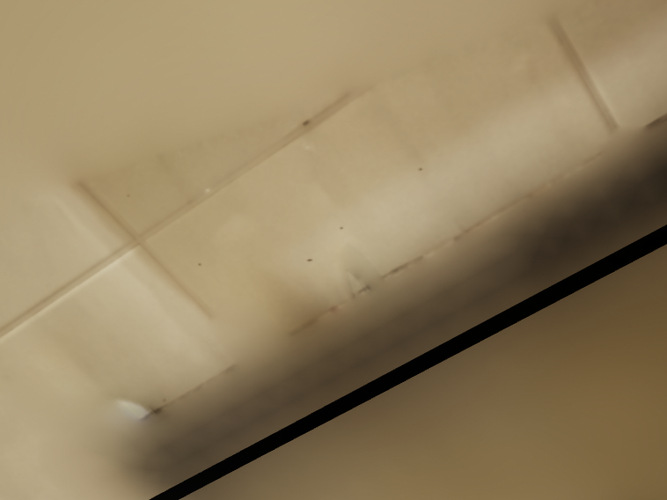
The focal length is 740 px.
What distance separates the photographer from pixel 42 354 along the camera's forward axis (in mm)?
659

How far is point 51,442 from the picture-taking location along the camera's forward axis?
71.5 centimetres

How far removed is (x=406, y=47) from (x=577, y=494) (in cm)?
47.9

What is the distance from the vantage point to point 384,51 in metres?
0.510

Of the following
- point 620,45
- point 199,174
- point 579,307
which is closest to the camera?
point 620,45

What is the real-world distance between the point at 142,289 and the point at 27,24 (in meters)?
0.224

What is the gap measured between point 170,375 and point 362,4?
366mm

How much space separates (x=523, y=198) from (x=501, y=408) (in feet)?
0.702

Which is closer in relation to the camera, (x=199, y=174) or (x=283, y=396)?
(x=199, y=174)

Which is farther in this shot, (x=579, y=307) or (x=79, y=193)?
(x=579, y=307)

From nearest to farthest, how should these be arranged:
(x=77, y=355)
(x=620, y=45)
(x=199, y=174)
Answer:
(x=620, y=45), (x=199, y=174), (x=77, y=355)

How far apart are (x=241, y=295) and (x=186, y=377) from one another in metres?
0.105

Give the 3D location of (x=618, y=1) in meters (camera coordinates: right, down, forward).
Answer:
(0.190, -0.166, 0.487)

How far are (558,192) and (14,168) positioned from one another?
41.4cm

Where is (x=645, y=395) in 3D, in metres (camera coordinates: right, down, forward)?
(0.280, 0.130, 0.663)

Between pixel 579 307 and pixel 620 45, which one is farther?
pixel 579 307

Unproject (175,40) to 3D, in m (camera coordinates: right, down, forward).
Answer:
(-0.109, -0.145, 0.511)

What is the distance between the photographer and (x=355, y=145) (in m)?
0.547

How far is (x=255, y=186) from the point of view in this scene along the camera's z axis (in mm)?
567

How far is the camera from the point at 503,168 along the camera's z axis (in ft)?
1.813

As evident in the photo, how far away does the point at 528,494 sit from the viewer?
73.3 centimetres

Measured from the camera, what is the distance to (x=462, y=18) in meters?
0.496

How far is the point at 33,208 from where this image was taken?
58.3 centimetres
